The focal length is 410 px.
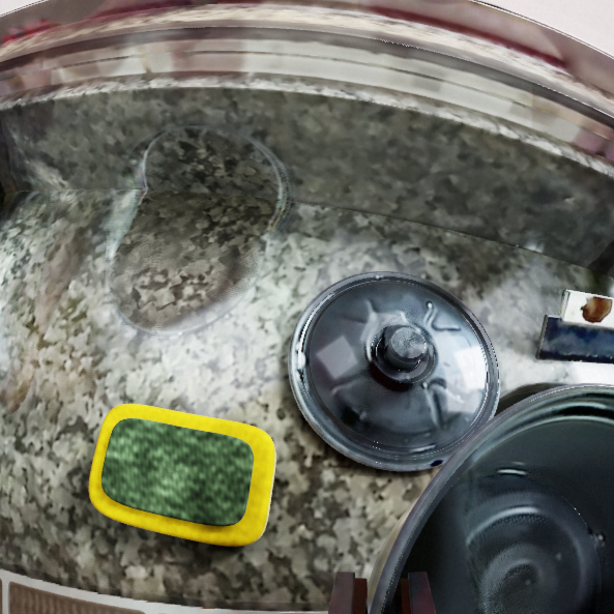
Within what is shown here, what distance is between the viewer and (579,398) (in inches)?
3.59

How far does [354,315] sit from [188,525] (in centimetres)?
15.3

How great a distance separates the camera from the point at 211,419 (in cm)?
20.7

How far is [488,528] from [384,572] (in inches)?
3.60

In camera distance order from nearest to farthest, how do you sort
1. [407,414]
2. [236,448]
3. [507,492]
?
1. [507,492]
2. [236,448]
3. [407,414]

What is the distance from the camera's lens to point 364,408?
217mm

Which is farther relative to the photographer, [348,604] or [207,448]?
[207,448]

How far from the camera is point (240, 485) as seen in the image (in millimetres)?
182

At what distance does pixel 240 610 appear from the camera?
165 mm

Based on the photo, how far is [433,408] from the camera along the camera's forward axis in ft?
0.710

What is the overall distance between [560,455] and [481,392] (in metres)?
0.104

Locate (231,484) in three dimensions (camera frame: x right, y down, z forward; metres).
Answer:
(-0.039, 0.084, 0.183)

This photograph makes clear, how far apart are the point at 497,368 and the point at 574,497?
113 mm

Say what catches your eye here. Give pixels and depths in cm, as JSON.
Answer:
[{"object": "black pot lid", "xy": [398, 385], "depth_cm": 22.2}, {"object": "squeegee", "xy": [600, 328], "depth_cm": 24.0}]

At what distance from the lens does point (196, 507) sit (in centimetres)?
17.8

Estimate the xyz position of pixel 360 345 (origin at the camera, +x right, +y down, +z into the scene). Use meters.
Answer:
(0.031, 0.022, 0.235)

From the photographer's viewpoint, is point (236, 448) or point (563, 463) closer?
point (563, 463)

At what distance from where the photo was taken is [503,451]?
12.1 cm
